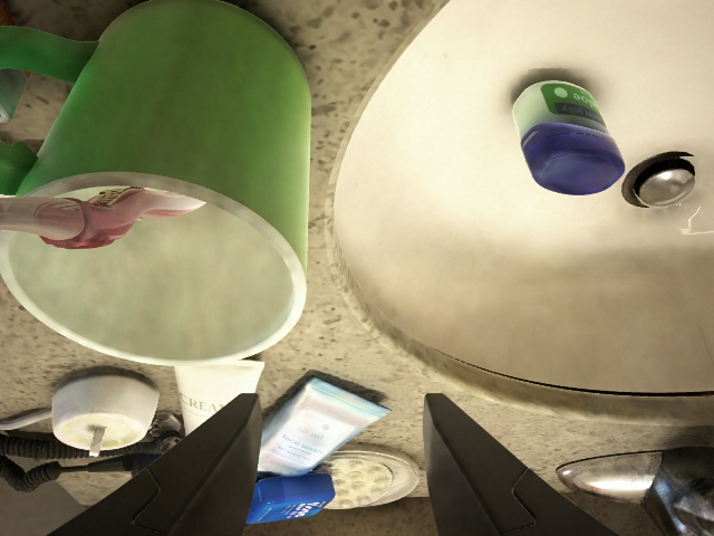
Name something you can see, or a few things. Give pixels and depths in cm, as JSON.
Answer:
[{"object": "white round charger", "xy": [80, 410], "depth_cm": 35.4}, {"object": "light blue tube", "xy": [293, 444], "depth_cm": 39.6}, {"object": "basin drain stopper", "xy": [676, 188], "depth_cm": 45.3}, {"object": "toothbrush", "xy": [117, 207], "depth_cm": 14.0}, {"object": "white cable", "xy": [13, 424], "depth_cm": 40.3}, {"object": "small capped container", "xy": [561, 147], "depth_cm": 34.1}]

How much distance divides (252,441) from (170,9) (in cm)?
12.7

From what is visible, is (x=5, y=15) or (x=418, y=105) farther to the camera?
(x=418, y=105)

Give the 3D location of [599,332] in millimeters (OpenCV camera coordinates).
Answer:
(169, 45, 471)

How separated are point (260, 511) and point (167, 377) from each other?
106 millimetres

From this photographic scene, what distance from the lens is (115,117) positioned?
158mm

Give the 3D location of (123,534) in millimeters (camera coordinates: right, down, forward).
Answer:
(-30, 35, 88)

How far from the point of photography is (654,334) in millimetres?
471

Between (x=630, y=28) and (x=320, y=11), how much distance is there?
0.216 m

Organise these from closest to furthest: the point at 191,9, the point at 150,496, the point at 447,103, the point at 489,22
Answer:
the point at 150,496 → the point at 191,9 → the point at 489,22 → the point at 447,103

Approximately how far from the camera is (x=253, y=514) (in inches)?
16.33

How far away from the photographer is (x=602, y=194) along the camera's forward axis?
46.5cm

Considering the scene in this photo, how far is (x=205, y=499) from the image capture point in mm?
104

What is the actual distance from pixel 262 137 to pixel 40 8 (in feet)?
0.306

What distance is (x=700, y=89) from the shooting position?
1.277ft

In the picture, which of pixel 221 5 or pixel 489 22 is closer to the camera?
pixel 221 5

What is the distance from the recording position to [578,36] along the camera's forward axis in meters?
0.354

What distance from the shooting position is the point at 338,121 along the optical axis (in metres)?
0.239
